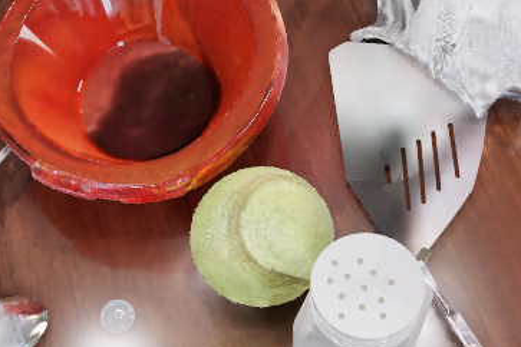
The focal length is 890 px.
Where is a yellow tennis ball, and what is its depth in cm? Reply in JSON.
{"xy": [256, 225], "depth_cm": 37.3}
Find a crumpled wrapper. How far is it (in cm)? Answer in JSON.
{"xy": [471, 48], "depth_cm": 44.2}
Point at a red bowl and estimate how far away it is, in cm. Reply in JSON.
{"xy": [178, 92], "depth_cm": 46.7}
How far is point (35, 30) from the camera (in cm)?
45.5
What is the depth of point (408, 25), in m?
0.47
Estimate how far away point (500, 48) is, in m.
0.44
